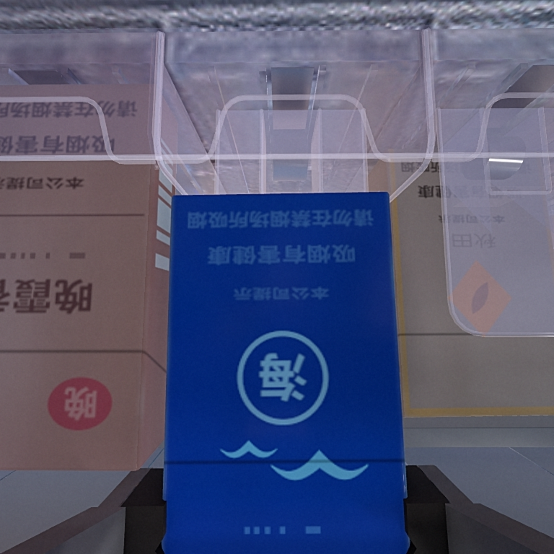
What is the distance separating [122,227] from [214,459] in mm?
57

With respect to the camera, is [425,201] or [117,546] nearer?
[117,546]

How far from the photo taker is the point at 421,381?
3.28 inches

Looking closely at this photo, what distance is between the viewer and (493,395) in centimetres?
8.4

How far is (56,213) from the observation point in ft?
0.20

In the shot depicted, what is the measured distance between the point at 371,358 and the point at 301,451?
0.087 ft

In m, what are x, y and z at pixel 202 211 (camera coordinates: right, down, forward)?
(-0.019, -0.016, 0.068)

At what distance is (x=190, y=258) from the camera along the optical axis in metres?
0.07

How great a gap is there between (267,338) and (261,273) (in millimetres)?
16

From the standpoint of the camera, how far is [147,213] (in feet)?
0.20

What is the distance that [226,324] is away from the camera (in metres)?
0.07

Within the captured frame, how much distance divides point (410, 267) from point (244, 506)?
0.261ft

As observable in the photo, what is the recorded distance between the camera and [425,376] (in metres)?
0.08

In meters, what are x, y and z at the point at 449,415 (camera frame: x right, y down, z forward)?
(0.052, 0.042, 0.082)

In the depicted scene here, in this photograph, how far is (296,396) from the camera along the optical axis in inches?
2.47

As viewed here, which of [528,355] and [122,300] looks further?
[528,355]
